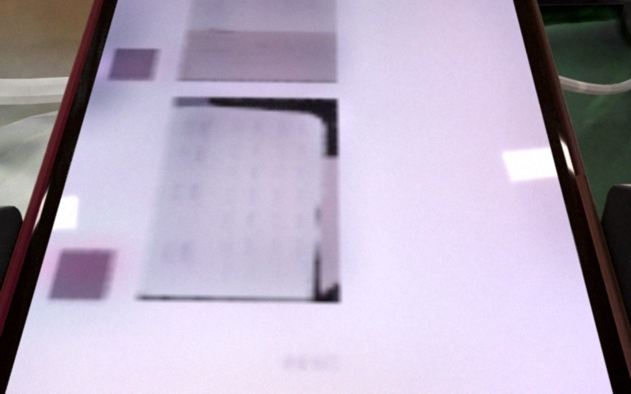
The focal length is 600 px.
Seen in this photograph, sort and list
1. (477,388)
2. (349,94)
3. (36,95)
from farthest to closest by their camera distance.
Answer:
(36,95)
(349,94)
(477,388)

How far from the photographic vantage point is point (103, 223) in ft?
0.266

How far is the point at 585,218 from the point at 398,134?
28 millimetres

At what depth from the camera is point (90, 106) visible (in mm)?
92

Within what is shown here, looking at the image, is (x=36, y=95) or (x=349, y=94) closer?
(x=349, y=94)

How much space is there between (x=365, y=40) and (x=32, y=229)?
0.059 meters

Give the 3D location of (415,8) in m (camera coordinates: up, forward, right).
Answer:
(0.033, 0.105, 0.017)

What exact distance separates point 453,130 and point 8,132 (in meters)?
0.374

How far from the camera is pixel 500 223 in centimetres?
8.1

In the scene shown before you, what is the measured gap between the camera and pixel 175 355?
0.071 meters

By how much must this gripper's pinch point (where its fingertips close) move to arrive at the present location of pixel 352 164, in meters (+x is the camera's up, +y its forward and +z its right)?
(0.010, 0.004, 0.006)

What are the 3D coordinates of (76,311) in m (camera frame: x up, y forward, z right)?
(-0.014, 0.074, -0.030)

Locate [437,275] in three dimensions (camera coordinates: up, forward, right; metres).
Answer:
(-0.010, 0.077, 0.016)

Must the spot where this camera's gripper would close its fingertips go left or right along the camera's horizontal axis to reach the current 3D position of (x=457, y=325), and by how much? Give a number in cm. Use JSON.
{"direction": "right", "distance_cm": 1.8}

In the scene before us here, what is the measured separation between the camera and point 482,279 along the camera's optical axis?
77 mm

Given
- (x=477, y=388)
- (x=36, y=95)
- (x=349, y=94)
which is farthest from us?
(x=36, y=95)

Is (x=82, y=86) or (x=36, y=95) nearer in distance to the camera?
(x=82, y=86)

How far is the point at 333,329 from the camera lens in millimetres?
73

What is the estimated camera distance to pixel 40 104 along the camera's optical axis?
414 mm

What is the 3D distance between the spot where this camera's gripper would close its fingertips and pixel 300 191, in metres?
0.007

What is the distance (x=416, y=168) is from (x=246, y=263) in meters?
0.028

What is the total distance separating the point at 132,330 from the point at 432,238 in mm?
40

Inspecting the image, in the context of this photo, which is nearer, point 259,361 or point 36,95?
point 259,361

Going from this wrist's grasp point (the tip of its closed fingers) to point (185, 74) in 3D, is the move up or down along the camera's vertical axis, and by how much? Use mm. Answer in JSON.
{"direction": "up", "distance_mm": 25}

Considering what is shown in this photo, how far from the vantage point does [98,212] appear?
0.082 m

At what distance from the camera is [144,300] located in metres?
0.075

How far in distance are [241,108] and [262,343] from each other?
0.037 metres
